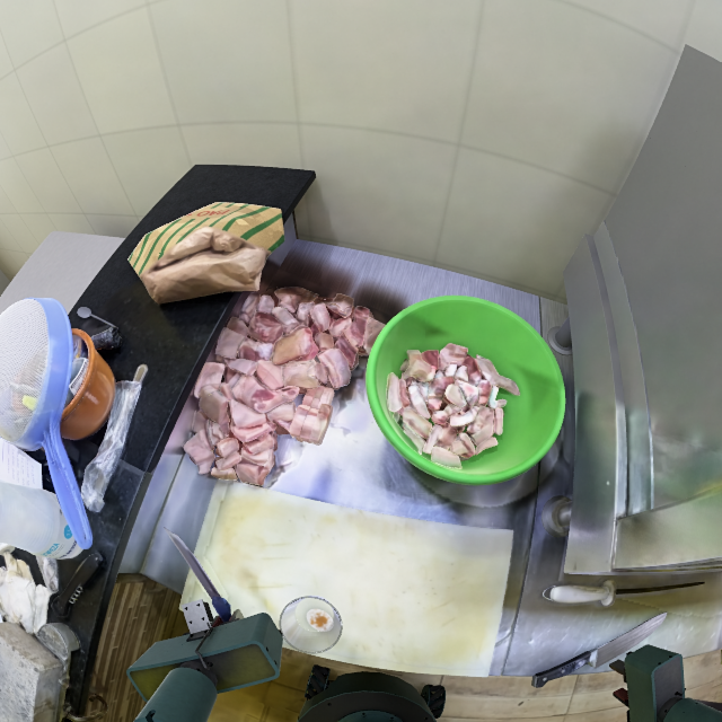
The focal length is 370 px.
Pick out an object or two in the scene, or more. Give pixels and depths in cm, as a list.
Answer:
- clear tumbler (324, 625): 46.1 cm
- brown paper bag (248, 232): 52.5 cm
- honing steel (564, 591): 46.1 cm
- sieve (26, 373): 29.4 cm
- green plastic bowl (525, 450): 51.8 cm
- knife (220, 604): 36.3 cm

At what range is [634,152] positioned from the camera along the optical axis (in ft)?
1.483

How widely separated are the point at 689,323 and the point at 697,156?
0.210 m

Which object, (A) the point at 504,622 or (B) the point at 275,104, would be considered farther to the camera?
(B) the point at 275,104

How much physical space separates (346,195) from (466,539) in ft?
2.397

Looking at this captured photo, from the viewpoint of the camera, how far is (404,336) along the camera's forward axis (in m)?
0.626

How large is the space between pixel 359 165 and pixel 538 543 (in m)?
0.804

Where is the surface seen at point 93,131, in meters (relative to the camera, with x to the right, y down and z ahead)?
(-0.763, -0.654, 0.699)

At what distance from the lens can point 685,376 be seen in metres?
0.284

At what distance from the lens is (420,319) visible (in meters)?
0.627

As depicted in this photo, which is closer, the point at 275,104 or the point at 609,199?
the point at 609,199

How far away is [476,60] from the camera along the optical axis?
0.432 m

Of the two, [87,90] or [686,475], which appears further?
[87,90]

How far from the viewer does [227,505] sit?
56.1 cm

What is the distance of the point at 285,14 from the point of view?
16.62 inches

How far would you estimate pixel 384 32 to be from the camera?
429mm

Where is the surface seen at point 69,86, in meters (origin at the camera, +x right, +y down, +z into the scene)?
(-0.789, -0.743, 0.561)

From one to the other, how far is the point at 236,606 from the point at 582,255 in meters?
0.857
